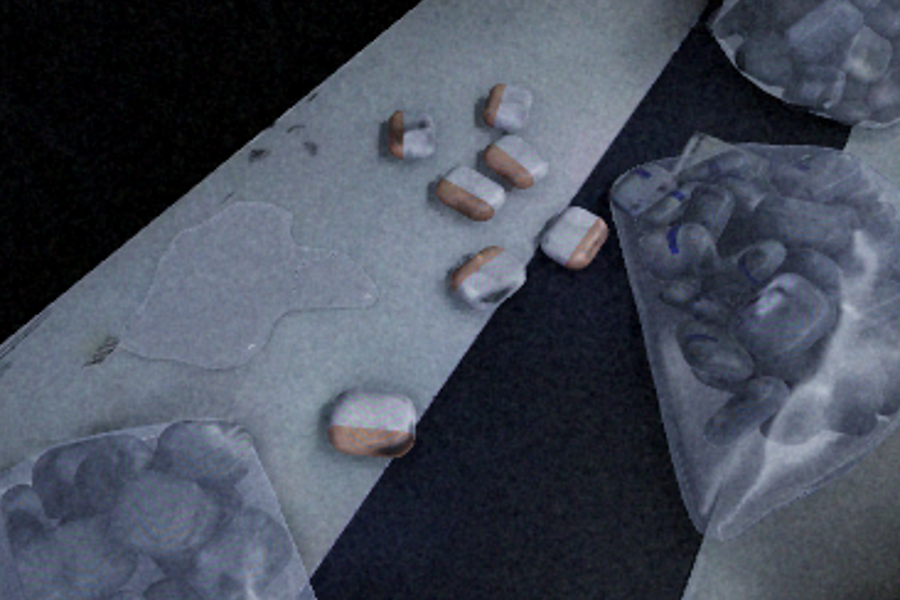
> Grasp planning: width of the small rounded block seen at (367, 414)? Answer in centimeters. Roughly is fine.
6 cm
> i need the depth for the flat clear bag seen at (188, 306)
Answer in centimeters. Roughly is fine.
49 cm
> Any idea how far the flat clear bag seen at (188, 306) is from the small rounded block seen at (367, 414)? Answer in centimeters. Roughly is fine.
18 cm
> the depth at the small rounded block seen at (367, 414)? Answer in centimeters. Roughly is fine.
42 cm
